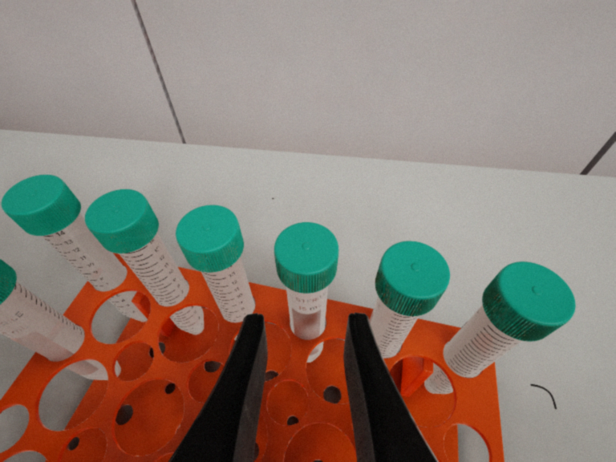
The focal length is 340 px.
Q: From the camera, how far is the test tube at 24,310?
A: From the lens, the test tube at 24,310 is about 12.7 centimeters away.
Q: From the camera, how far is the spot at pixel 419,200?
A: From the lens, the spot at pixel 419,200 is about 29.1 centimeters away.
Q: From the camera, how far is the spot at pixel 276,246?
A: From the lens, the spot at pixel 276,246 is about 11.4 centimeters away.
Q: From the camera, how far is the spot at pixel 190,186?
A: From the lens, the spot at pixel 190,186 is about 30.3 centimeters away.
